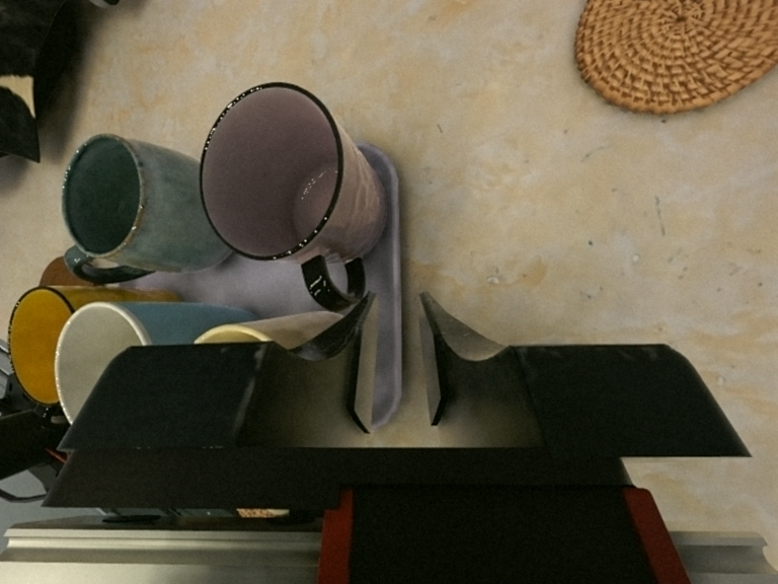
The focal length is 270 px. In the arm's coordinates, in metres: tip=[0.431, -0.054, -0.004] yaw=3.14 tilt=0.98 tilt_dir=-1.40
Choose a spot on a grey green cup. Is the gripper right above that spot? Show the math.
Grey green cup: at (104, 189)
Where the gripper would land: (418, 289)
Gap right in the picture ≈ -0.233 m
Gap up in the picture ≈ 0.083 m
Picture right, in the arm's axes = (cos(yaw), sin(yaw)) = (cos(3.14), sin(3.14)) = (-1.000, 0.002)
Picture up, in the arm's axes = (-sin(yaw), cos(yaw)) = (-0.002, -1.000)
Move = gap right × picture right + gap up × picture up = -0.233 × (-1.000, 0.002) + 0.083 × (-0.002, -1.000) = (0.233, -0.083) m
Target = tip + move = (0.431, -0.054) + (0.233, -0.083) = (0.664, -0.137) m
Length of the move = √(0.233² + (-0.083)²) = 0.247 m
Lined up (within 0.02 m)? 0.247 ≥ 0.02, so no
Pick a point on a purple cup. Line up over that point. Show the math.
Purple cup: at (278, 184)
Where the gripper would land: (418, 289)
Gap right in the picture ≈ -0.098 m
Gap up in the picture ≈ 0.081 m
Picture right, in the arm's axes = (cos(yaw), sin(yaw)) = (cos(3.14), sin(3.14)) = (-1.000, 0.002)
Picture up, in the arm's axes = (-sin(yaw), cos(yaw)) = (-0.002, -1.000)
Move = gap right × picture right + gap up × picture up = -0.098 × (-1.000, 0.002) + 0.081 × (-0.002, -1.000) = (0.098, -0.081) m
Target = tip + move = (0.431, -0.054) + (0.098, -0.081) = (0.529, -0.135) m
Length of the move = √(0.098² + (-0.081)²) = 0.127 m
Already lined up (within 0.02 m)? 0.127 ≥ 0.02, so no
